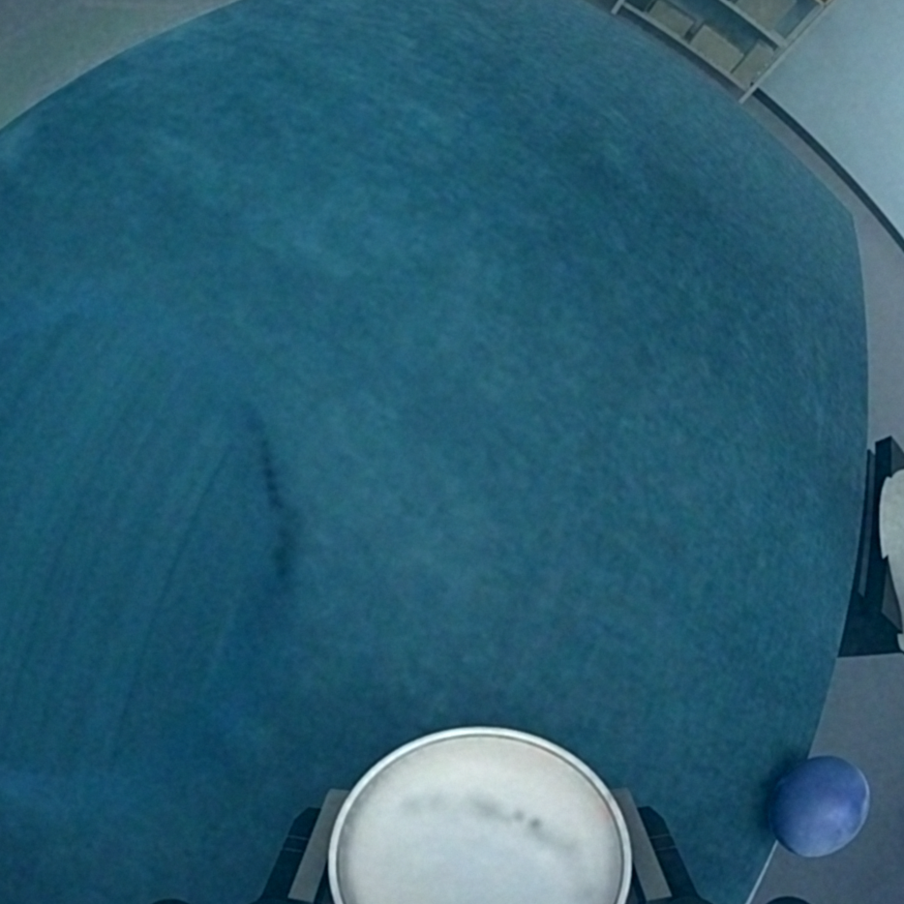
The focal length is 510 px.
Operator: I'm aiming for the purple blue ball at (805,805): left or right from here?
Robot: Right
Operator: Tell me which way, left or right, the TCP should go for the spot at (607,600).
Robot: Right
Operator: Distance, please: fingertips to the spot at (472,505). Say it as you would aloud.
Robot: Fourteen centimetres
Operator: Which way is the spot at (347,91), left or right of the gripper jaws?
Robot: Left
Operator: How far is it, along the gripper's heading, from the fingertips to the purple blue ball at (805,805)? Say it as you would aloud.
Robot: Eight centimetres
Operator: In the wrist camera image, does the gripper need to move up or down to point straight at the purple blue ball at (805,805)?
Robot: Down
